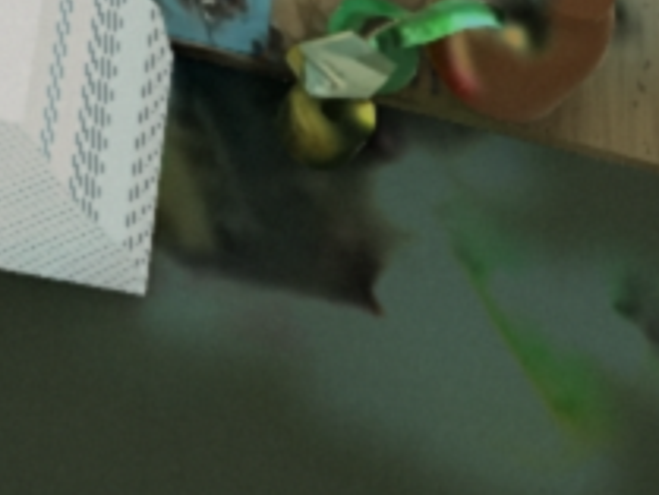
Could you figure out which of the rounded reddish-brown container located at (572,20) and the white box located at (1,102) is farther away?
the rounded reddish-brown container
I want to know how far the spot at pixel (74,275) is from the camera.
Roughly 0.996 m.
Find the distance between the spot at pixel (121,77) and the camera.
0.997 m from the camera.
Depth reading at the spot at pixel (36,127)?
About 0.909 m.
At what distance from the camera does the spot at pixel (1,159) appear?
Roughly 0.918 m from the viewpoint.
